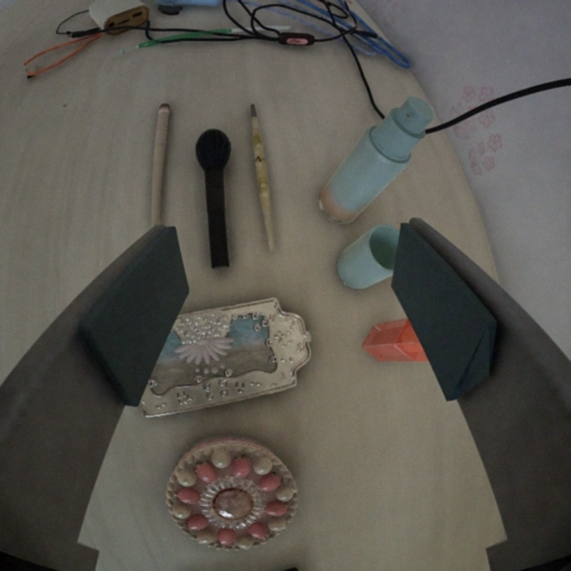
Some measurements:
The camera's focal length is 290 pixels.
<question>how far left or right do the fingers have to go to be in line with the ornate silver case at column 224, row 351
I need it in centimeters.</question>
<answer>For the ornate silver case at column 224, row 351: 3.7 cm left.</answer>
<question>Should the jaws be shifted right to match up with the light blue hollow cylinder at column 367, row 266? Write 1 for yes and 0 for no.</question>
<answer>1</answer>
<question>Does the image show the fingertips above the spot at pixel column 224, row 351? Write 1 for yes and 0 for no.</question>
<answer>1.</answer>
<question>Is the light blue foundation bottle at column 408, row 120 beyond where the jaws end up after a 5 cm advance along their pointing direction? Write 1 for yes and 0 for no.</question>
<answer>1</answer>
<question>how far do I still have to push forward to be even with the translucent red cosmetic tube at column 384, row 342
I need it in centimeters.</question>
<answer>Around 5.5 cm forward.</answer>
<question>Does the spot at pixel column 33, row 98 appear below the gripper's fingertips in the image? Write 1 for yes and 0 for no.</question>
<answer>0.</answer>
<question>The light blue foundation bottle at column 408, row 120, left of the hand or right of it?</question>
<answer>Right, judging by the image.</answer>
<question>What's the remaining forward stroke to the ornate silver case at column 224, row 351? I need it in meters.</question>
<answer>0.045 m.</answer>
